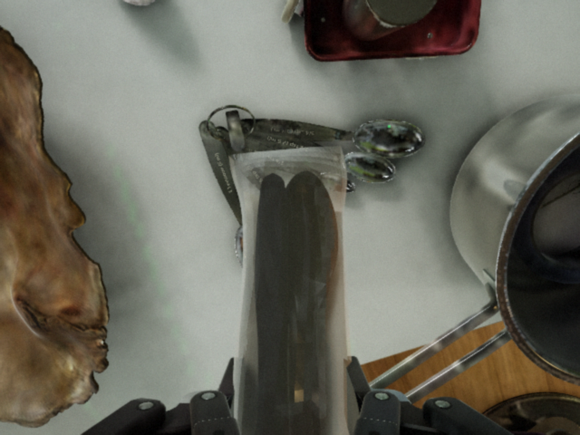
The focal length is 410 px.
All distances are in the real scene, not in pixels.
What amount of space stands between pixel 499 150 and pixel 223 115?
18.3 centimetres

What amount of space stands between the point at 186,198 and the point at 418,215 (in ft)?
0.58

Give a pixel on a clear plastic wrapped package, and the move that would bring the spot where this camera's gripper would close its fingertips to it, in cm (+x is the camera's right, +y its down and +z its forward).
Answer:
(276,368), offset (-0.6, -2.0, -4.3)

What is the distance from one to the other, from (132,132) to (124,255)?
9.8 cm

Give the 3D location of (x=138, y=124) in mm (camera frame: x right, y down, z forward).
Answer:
(-109, -67, 294)

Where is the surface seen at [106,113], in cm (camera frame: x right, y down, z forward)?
(-13.0, -7.4, 29.2)

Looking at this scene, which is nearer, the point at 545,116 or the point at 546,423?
the point at 545,116

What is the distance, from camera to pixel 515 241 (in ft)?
0.96

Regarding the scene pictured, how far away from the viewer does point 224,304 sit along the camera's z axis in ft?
1.12

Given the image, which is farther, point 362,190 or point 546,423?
point 546,423

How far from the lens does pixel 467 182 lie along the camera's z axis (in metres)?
0.28

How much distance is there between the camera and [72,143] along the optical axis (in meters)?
0.30

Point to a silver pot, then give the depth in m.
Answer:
(483,229), 0.243 m

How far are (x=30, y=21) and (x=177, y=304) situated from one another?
229 mm

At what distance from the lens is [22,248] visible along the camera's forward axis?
1.005ft

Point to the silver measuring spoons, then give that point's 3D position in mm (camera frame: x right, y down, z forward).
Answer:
(406,136), at (82, -57, 291)

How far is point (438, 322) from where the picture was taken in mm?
346

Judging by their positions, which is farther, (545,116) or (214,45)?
(214,45)

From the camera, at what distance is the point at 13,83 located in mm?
247

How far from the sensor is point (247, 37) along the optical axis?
27.5cm
